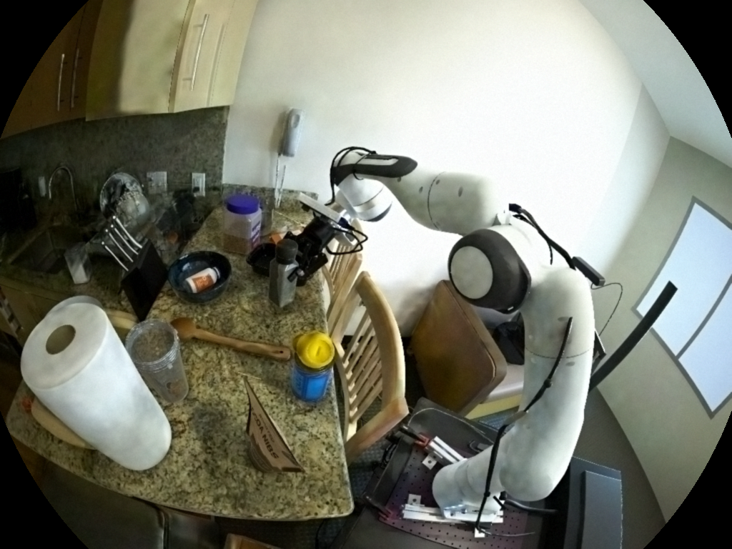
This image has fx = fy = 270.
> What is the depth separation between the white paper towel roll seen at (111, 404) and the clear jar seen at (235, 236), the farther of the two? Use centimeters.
Around 61.5 cm deeper.
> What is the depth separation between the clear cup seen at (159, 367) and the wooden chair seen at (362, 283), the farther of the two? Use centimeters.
Around 49.1 cm deeper.
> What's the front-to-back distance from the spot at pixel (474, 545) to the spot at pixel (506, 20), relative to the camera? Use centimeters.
About 36.3 cm.
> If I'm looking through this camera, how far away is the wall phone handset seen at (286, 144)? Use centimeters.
Estimated at 98.4 cm.
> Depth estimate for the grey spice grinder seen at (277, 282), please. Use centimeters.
About 62.9 cm from the camera.
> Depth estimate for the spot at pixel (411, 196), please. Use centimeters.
Around 45.0 cm.
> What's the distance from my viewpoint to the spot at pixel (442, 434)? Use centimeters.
About 72.3 cm from the camera.
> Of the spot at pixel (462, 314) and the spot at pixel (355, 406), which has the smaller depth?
The spot at pixel (355, 406), I think.
